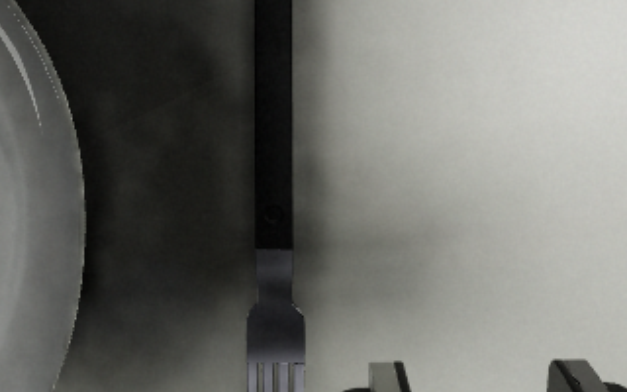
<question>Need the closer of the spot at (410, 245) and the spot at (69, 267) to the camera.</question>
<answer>the spot at (69, 267)</answer>
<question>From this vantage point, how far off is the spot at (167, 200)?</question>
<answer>0.26 meters</answer>
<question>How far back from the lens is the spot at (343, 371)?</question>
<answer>0.28 meters</answer>
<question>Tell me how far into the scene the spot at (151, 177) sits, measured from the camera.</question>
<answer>0.26 meters</answer>
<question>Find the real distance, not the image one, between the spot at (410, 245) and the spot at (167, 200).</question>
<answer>0.08 meters</answer>
